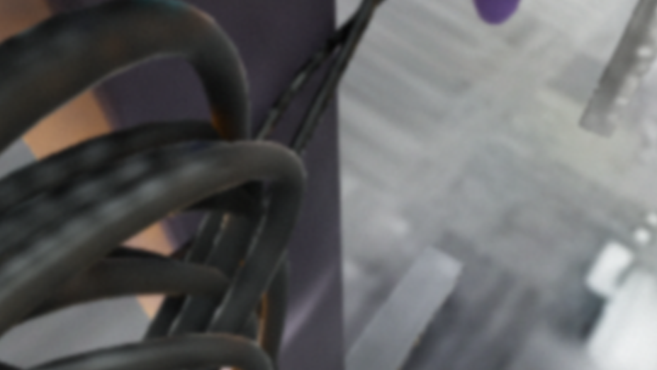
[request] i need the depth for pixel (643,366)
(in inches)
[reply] Its depth is about 27.7in.
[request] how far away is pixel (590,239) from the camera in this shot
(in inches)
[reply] I'd estimate 33.3in.
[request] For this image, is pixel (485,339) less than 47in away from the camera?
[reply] Yes
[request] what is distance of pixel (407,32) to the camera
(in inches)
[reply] I'd say 46.7in.
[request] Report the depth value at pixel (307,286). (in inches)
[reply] Roughly 10.9in.
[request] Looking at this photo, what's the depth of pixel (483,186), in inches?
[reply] Looks like 36.5in.
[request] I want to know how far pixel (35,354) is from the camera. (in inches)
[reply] Looks like 31.8in.
